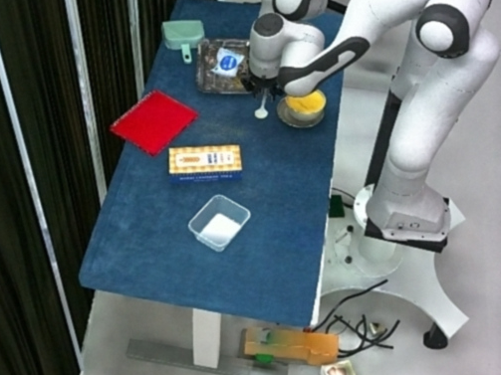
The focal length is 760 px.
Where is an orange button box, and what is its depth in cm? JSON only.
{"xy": [274, 349], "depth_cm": 256.7}
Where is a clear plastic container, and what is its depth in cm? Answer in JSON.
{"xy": [212, 216], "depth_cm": 209.7}
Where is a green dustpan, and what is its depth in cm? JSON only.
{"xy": [177, 33], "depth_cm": 254.8}
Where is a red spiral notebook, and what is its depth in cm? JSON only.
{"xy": [153, 132], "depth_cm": 228.9}
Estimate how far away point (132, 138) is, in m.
2.274
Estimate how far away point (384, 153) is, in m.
2.521
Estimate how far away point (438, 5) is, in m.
1.502
